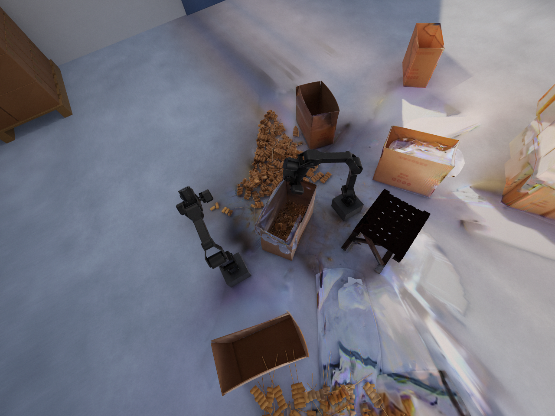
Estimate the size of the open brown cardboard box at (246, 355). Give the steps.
Real size ≈ 39.8 cm
Edges: (216, 368), (302, 334)
Size in the image = sqrt((302 - 216)^2 + (368 - 334)^2) = 92 px
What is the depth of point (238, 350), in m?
1.298
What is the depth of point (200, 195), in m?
1.270
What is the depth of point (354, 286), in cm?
139.2
